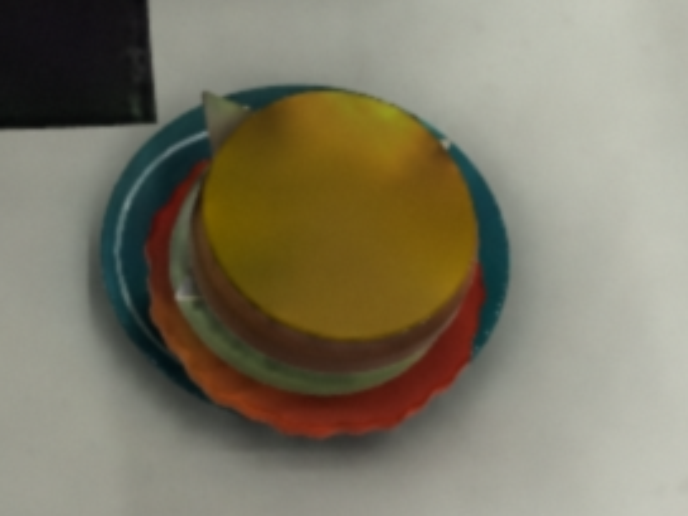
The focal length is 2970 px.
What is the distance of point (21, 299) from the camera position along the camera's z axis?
0.722 metres

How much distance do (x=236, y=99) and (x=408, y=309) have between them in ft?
0.321

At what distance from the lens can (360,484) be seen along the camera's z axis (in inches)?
27.55

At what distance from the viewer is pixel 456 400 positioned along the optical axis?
71.4cm

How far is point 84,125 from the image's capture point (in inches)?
29.58

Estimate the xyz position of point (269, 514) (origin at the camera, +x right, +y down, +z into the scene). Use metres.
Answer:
(-0.017, 0.060, 0.694)

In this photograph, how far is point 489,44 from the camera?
0.775 metres

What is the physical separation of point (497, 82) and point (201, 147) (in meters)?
0.082

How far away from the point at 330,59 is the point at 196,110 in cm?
4.4

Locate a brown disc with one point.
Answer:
(244, 325)

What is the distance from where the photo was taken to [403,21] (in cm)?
77.7

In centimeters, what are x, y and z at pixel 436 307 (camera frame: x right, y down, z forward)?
(2.1, 1.1, 67.7)

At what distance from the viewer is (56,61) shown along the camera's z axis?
2.499 ft

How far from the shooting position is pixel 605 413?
2.347 feet

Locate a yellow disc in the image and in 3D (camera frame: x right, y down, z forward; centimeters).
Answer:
(380, 251), at (0.8, -0.1, 68.1)

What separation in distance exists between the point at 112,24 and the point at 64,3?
0.014 m
